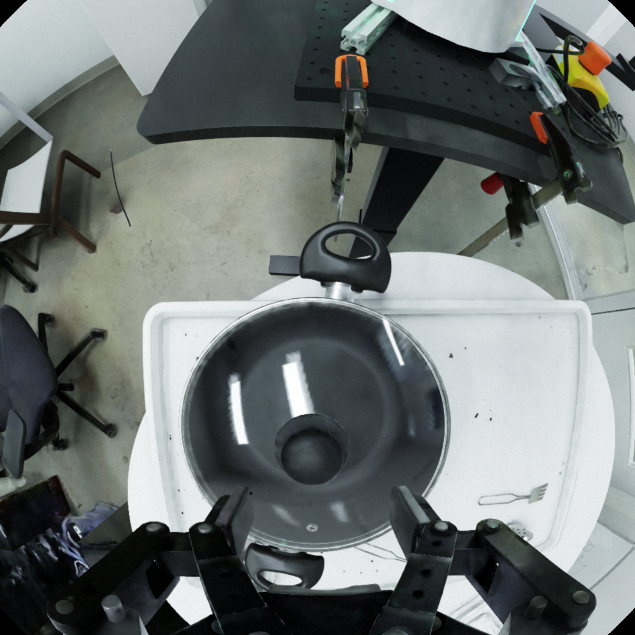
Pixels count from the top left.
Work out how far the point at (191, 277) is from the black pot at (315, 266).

96.7 centimeters

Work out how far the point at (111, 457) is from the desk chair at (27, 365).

58.5 centimeters

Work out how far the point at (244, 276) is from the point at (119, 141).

111.5 centimeters

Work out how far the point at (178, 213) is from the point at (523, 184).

121.4 centimeters

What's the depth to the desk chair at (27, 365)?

66.6 centimeters

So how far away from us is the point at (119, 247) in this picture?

109.1 centimeters

